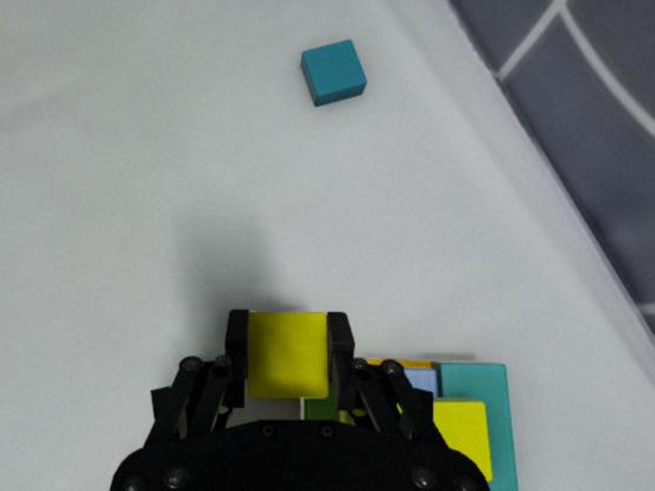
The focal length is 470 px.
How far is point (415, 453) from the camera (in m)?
0.121
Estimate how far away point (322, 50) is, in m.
0.274
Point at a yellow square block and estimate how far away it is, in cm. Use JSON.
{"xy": [275, 355], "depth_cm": 17.5}
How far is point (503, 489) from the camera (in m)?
0.206
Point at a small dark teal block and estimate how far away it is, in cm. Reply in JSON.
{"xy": [334, 70], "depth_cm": 27.1}
